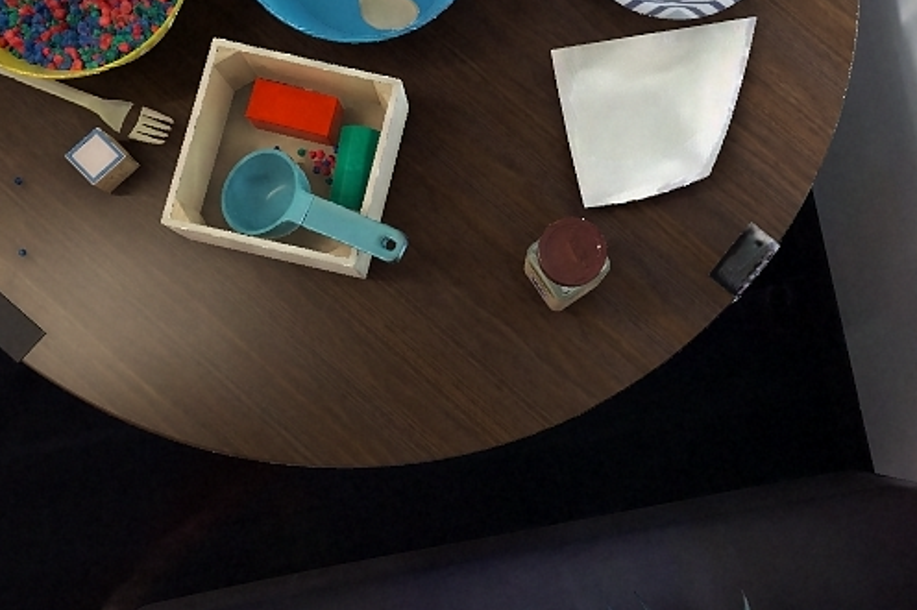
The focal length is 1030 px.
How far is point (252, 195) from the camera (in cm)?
73.2
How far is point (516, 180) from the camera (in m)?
0.754
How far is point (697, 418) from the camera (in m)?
1.771
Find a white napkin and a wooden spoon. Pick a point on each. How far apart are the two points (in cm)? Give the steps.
White napkin: pixel (646, 146), depth: about 75.2 cm
Wooden spoon: pixel (376, 2), depth: about 72.0 cm
Offset in the image plane: about 21.6 cm
Depth offset = 75.2 - 72.0 = 3.2 cm
Total distance = sqrt(offset in the image plane^2 + depth offset^2) = sqrt(21.6^2 + 3.2^2) = 21.8 cm
